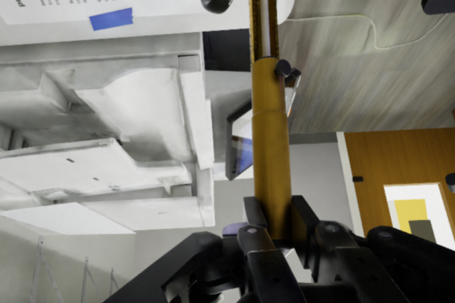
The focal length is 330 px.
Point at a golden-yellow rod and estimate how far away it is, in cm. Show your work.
Position in the image: (277, 169)
Edges: (251, 129), (288, 128)
Size in the image = sqrt((288 - 251)**2 + (129 - 128)**2) = 37 px
Physical size ~ 1.9 cm
Distance = focal length * physical size / size in the image = 330 * 1.9 / 37 = 16.9 cm
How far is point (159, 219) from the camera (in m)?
0.821
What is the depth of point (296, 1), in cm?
156.5
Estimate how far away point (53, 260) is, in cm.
126.8
